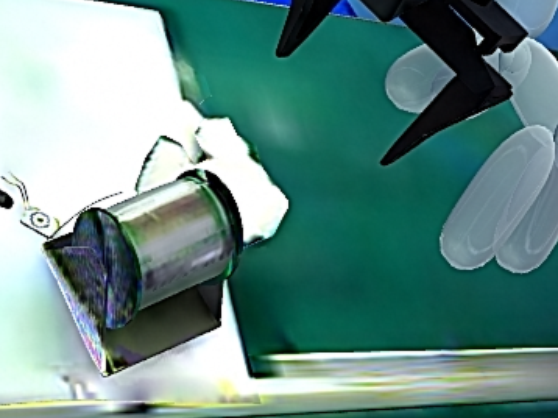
Input: Depth to the spool @ (116, 287), please. Use m.
Output: 0.503
Input: Depth to point (94, 303), please. Use m.
Output: 0.513
Input: Depth to point (180, 295), please. Use m.
Output: 0.566
Input: Depth to point (195, 244), please. Use m.
Output: 0.513
Input: Depth to point (56, 239), please. Use m.
Output: 0.555
Input: Depth to point (95, 328), please. Use m.
Output: 0.516
Input: Distance of point (187, 304) from camera < 0.24 meters? (yes/no)
Output: No
